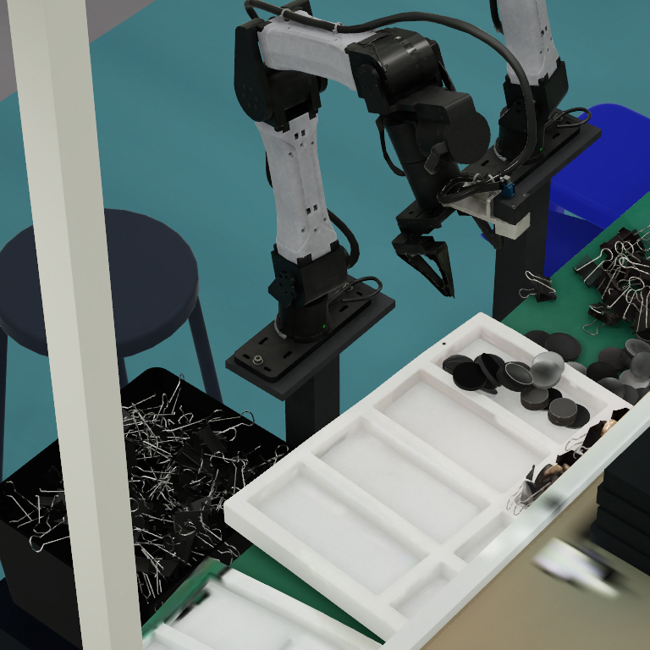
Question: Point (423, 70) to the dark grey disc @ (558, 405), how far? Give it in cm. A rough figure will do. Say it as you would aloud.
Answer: Fifty-three centimetres.

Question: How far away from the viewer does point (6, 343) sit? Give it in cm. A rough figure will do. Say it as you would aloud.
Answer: Three hundred fifty-nine centimetres.

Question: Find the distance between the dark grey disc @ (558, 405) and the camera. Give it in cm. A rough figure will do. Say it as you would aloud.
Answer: Two hundred eighty-one centimetres.

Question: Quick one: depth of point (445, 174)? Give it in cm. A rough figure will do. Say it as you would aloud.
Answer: Two hundred fifty-one centimetres.

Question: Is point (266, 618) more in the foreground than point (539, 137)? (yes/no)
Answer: Yes.

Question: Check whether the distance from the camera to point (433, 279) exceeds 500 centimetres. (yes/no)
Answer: No.

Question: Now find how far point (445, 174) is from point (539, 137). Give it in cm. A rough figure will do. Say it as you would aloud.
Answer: Sixty-seven centimetres.

